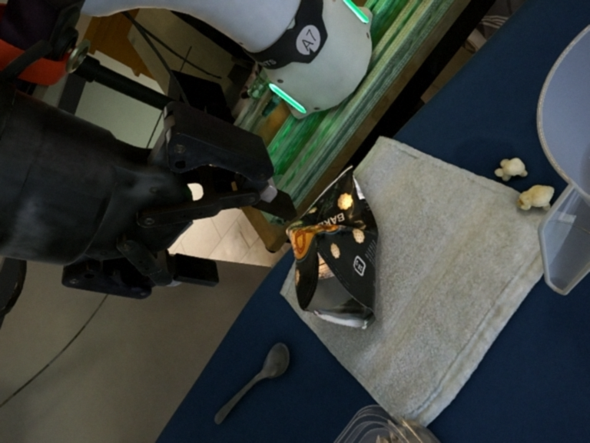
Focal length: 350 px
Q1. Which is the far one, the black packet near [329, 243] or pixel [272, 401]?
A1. Pixel [272, 401]

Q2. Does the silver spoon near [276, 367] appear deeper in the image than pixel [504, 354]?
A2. Yes

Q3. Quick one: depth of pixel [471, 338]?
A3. 11.7 in

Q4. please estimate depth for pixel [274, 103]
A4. 22.0 in

